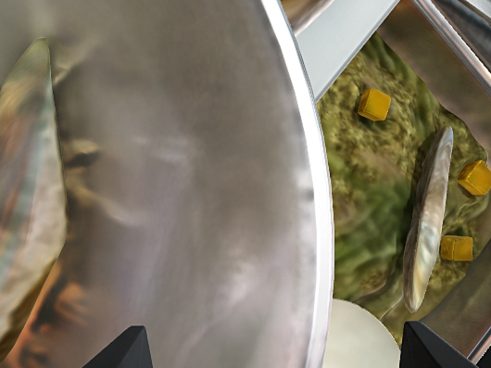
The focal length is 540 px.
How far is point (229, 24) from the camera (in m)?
0.15
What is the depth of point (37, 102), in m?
0.20
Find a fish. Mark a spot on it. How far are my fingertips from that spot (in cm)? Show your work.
Where the fingertips would meet: at (274, 347), depth ≈ 10.9 cm
Fish: at (425, 224), depth ≈ 35.0 cm
Forward = object depth − fingertip depth = 35.0 − 10.9 = 24.1 cm
Right of the fingertips ≈ 10.9 cm
Down from the fingertips ≈ -1.4 cm
Distance = √(forward² + right² + down²) = √(24.1² + 10.9² + (-1.4)²) = 26.5 cm
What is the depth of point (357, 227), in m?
0.36
